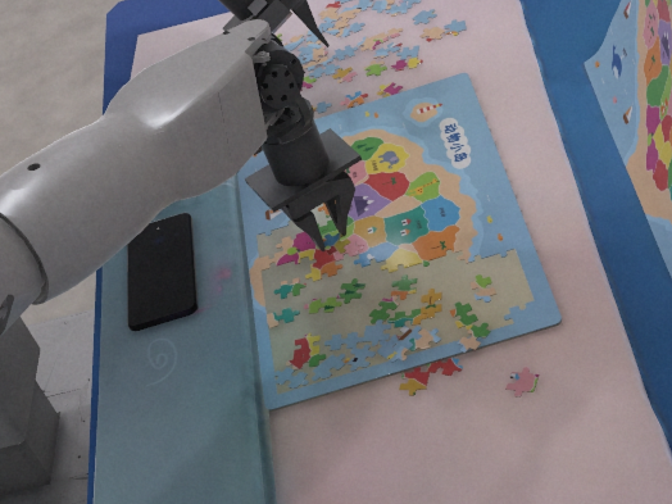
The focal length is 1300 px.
Q1. distance the surface at (48, 21) and the map puzzle board at pixel (445, 169)
In feet, please. Digits only.
A1. 6.3

Q2. The black phone at pixel (151, 296) — depth, in feet? Digits only.
A2. 4.6

Q3. The surface at (434, 60) is how far from the camera, in feet? Digits only.
A3. 5.3

Q4. Is it the map reference poster at pixel (664, 110) or the surface at (48, 21) that's farther from the camera?
A4. surface at (48, 21)

Q5. Which sits further from the lens, the surface at (128, 503) or the map puzzle board at pixel (445, 169)?
A5. map puzzle board at pixel (445, 169)

Q6. what is distance between the map reference poster at pixel (664, 110) and the black phone at pixel (151, 296)
In feet, please. Digits only.
A6. 1.9

